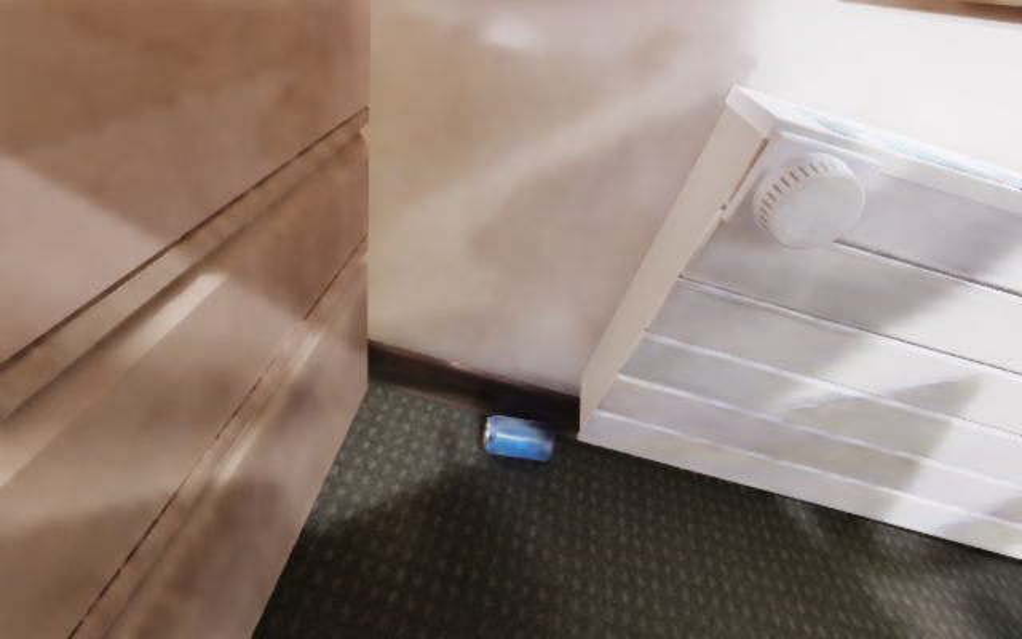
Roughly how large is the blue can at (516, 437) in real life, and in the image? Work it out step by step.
True size ≈ 12.8 cm
Endpoints: (482, 432), (555, 443)
Apparent size = √((555 − 482)² + (443 − 432)²) = 74 px
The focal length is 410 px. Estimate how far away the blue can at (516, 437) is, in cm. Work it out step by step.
Depth = focal length × true size / apparent size = 410 × 12.8 / 74 = 70.9 cm
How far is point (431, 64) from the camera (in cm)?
41.7
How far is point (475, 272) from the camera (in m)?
0.576
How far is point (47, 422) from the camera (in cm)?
15.1
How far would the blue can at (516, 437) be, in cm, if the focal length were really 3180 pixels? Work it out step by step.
Depth = focal length × true size / apparent size = 3180 × 12.8 / 74 = 550.1 cm
